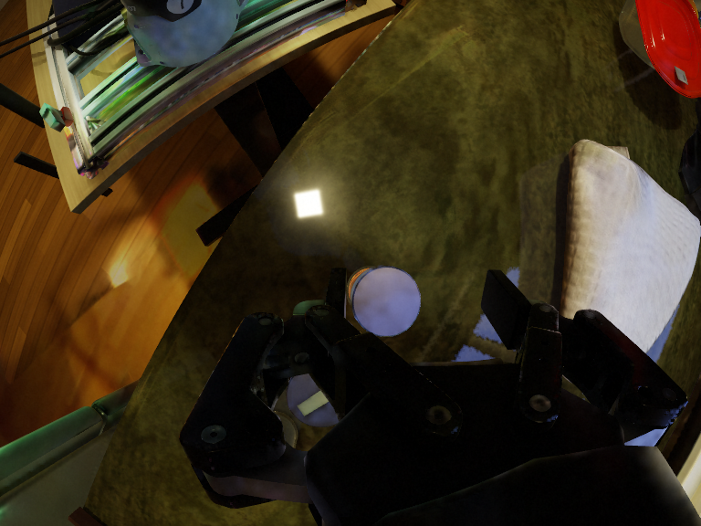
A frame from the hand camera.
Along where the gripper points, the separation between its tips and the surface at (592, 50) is 0.262 m.
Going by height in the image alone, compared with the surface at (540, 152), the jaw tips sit lower.
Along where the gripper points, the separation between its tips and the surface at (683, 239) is 0.095 m.
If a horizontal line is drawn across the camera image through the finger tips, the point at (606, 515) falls below it.
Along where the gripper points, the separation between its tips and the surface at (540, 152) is 0.183 m.
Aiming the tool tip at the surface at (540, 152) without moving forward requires 0.170 m to the right and 0.055 m up.
